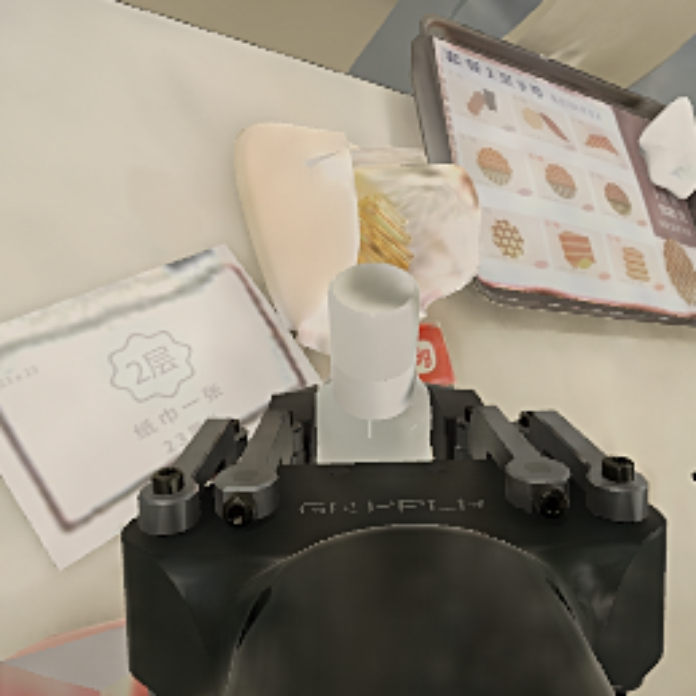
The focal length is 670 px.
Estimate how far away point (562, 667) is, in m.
0.066
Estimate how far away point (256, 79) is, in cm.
50.3
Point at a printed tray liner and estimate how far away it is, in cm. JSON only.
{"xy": [528, 154], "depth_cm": 64.3}
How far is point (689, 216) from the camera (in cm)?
77.0
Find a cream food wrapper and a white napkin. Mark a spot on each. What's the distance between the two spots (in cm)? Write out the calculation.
Cream food wrapper: pixel (299, 256), depth ≈ 41.5 cm
White napkin: pixel (681, 141), depth ≈ 75.7 cm
Difference across the image ≈ 42.5 cm
Depth difference = 75.7 − 41.5 = 34.2 cm
Straight-line distance = √(difference across the image² + depth difference²) = √(42.5² + 34.2²) = 54.6 cm
